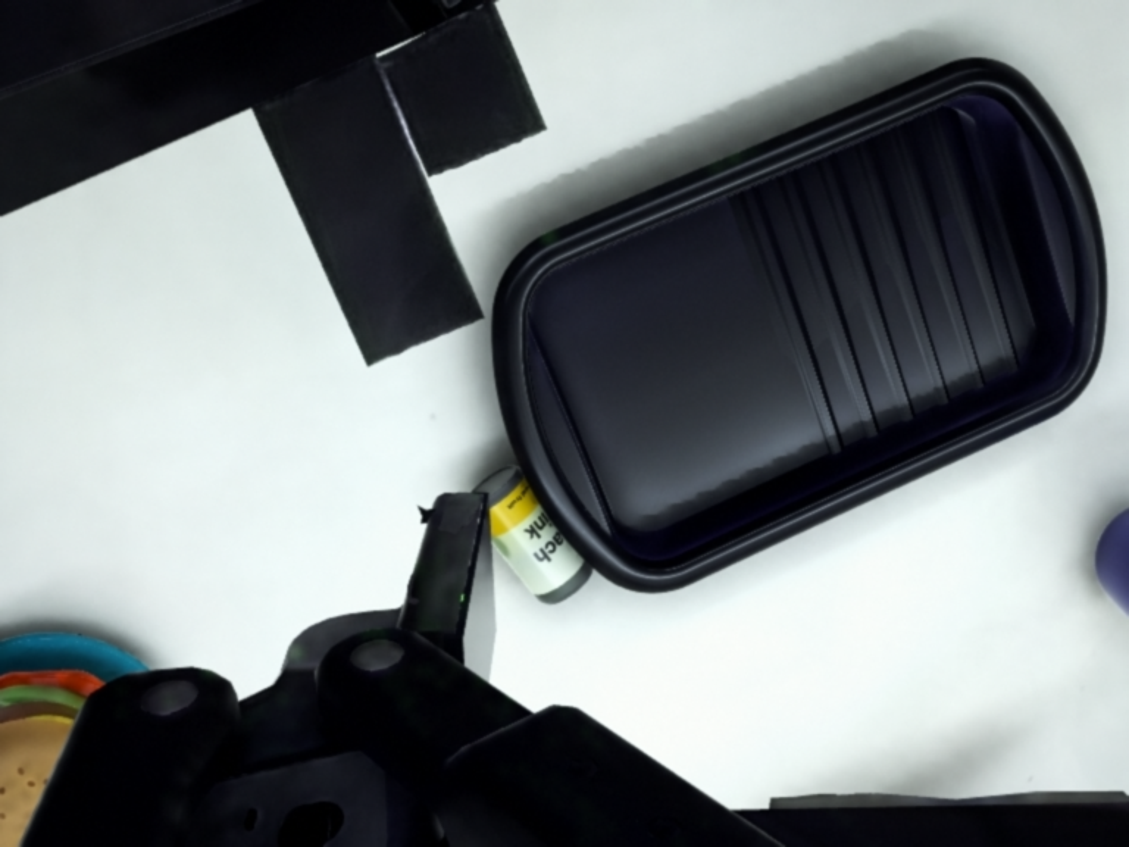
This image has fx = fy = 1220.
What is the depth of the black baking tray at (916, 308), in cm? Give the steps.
Actual span ≈ 25.6 cm
Opposite edges: (514, 454), (1094, 197)
Span in the image = √((1094 − 514)² + (454 − 197)²) = 634 px
Distance from the camera = focal length × actual span / span in the image = 1220 × 25.6 / 634 = 49.3 cm
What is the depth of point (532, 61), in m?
0.47
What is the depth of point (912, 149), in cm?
50.1
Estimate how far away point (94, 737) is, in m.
0.10
